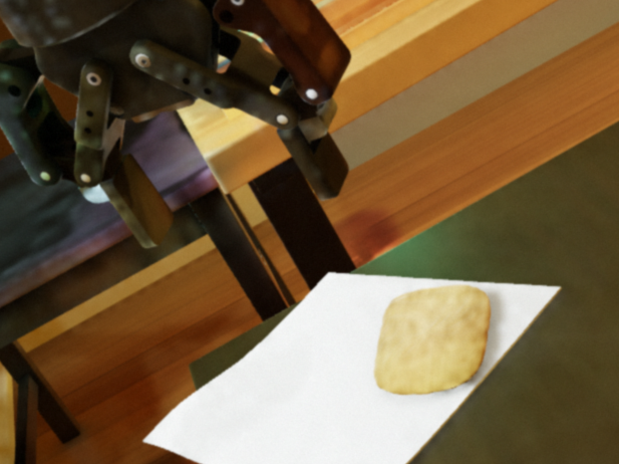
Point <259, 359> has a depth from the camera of 102.2 cm.
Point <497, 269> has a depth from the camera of 98.7 cm.
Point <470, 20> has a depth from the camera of 122.9 cm.
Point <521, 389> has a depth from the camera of 88.0 cm.
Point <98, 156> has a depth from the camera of 74.0 cm.
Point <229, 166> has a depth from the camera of 122.5 cm.
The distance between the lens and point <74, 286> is 212.5 cm.
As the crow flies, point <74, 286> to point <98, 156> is 140.2 cm.
